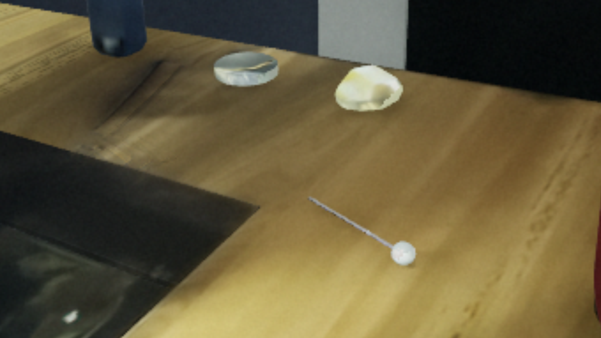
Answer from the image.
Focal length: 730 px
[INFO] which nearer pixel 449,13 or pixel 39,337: Pixel 39,337
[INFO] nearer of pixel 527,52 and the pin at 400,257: The pin at 400,257
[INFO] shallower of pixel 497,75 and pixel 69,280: Pixel 69,280
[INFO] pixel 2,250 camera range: 0.206 m
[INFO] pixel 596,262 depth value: 0.114 m
